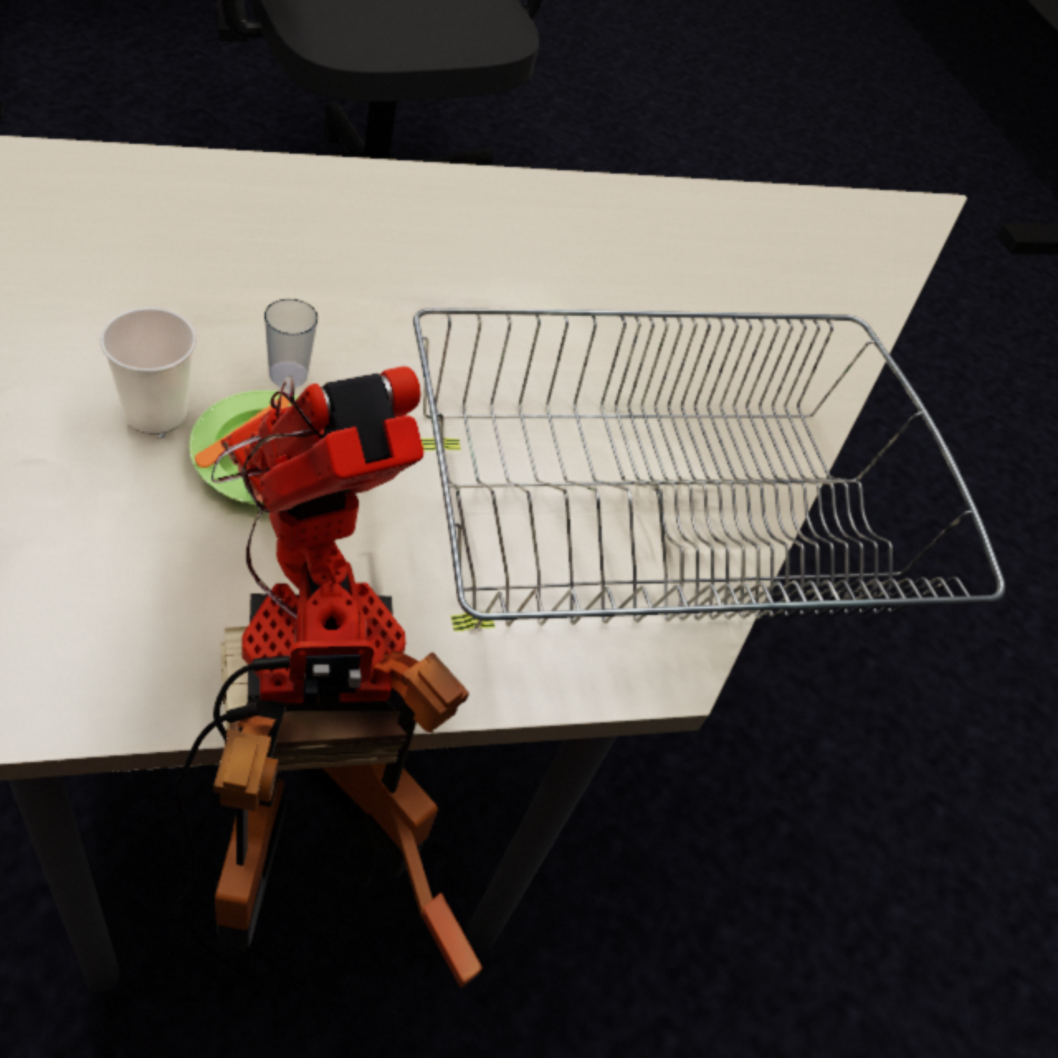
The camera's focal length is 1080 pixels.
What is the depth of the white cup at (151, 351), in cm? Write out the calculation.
Actual size ~ 10.0 cm
Edge pixels: (137, 309), (176, 426)
Apparent size = sqrt((176 - 137)**2 + (426 - 309)**2) = 123 px
Depth = focal length * actual size / apparent size = 1080 * 10.0 / 123 = 87.8 cm
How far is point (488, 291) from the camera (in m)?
1.074
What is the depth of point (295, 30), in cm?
182.6
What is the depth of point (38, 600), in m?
0.790
